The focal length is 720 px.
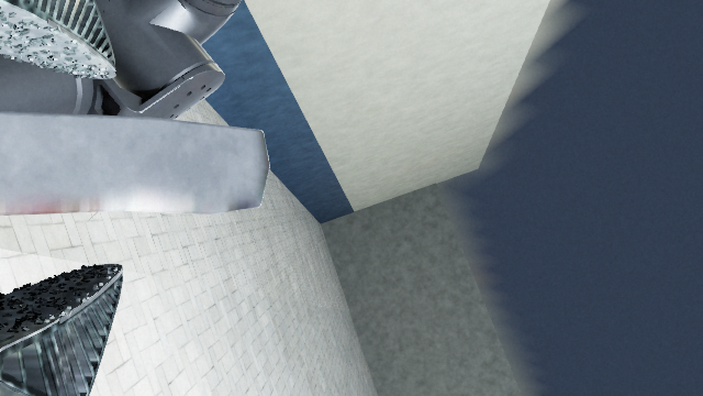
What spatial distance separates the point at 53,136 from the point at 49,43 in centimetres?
2.6

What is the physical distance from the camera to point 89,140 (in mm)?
185

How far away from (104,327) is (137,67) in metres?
0.440

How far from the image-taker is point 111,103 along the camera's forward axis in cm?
57.0

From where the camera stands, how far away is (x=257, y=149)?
8.99 inches

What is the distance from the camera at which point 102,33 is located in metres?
0.177

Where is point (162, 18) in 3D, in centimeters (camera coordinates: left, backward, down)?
(15.4, -58.4, -14.6)

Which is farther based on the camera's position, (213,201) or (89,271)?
(213,201)

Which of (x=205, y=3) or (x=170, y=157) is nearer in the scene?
(x=170, y=157)

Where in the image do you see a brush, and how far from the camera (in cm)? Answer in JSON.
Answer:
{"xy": [131, 155], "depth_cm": 19.4}

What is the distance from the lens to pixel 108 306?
17.7 centimetres

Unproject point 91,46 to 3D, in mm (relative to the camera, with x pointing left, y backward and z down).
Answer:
(61, -170, -36)

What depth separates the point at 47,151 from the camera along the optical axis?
0.581ft

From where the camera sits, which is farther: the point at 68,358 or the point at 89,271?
the point at 89,271

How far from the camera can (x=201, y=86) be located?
0.601 m

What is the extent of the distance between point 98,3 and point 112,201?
0.440 metres

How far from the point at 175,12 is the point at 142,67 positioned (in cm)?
5.3

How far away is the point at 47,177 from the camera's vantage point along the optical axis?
0.581 ft
